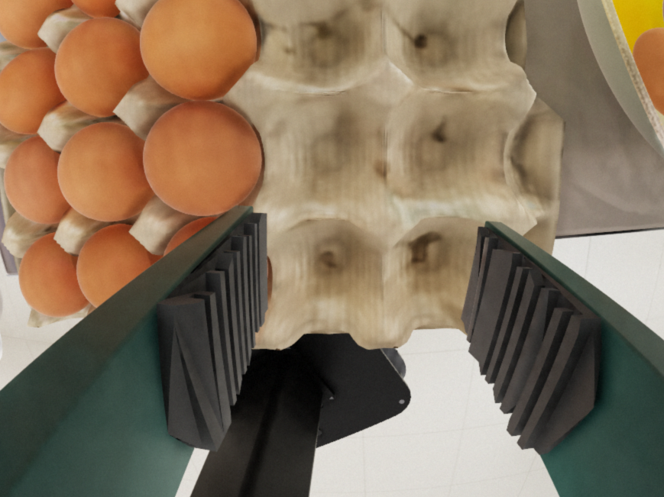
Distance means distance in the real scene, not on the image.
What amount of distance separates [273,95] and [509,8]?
0.322ft

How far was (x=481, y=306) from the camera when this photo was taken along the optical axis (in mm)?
66

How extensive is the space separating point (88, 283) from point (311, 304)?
103 millimetres

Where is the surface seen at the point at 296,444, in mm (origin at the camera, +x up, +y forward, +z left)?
(-337, 568, 62)

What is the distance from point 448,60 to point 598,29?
0.07 metres

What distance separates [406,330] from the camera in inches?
6.01

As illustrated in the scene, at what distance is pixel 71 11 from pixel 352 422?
2.900ft

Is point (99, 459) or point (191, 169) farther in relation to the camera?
point (191, 169)

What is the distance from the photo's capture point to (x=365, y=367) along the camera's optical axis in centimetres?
75.3

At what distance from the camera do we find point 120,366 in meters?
0.03

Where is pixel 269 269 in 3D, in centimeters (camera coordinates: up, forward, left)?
(-1.0, 16.8, 2.9)

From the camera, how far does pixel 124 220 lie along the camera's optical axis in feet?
0.51

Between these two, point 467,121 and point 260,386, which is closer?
point 467,121

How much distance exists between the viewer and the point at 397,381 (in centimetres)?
76.0

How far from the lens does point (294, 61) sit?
0.483ft

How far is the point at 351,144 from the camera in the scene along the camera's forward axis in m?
0.16
